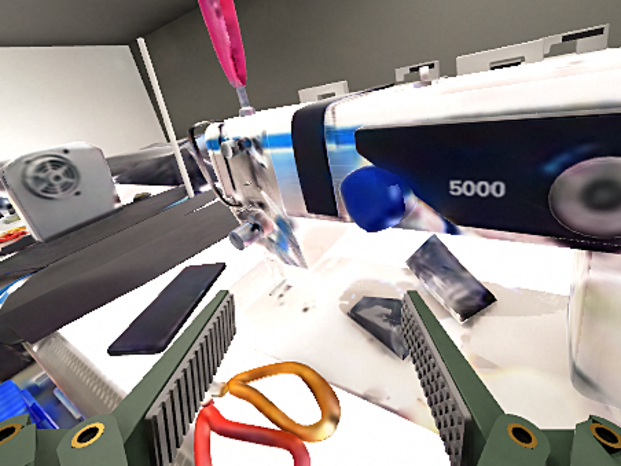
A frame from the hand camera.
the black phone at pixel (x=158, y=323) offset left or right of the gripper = Left 21.1 cm
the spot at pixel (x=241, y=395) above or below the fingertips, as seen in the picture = Below
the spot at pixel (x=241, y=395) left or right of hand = Left
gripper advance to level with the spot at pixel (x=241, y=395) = 7.4 cm
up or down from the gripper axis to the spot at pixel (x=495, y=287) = Down
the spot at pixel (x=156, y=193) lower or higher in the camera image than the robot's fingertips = Higher
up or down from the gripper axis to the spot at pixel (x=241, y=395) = Down
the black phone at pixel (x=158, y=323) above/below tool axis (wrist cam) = Down 14.2 cm
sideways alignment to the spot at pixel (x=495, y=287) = Right 19.0 cm
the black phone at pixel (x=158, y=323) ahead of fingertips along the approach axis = 18.8 cm
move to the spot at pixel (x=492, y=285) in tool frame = Right 18.9 cm, then down 7.4 cm, then forward 16.0 cm
